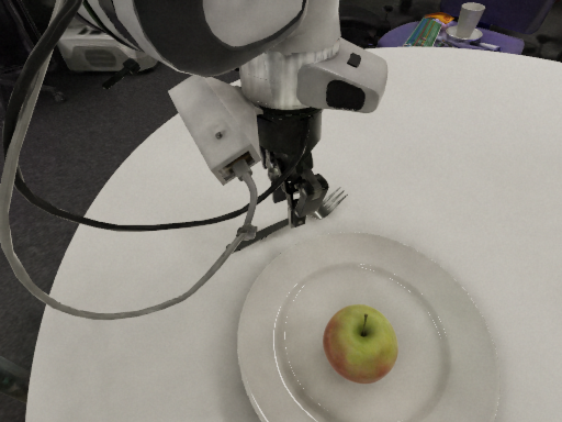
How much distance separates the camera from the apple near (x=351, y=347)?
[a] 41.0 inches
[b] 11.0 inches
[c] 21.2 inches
b
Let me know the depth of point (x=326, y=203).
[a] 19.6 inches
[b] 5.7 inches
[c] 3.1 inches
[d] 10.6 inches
a
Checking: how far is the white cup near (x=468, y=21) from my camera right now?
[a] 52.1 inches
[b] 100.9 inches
a
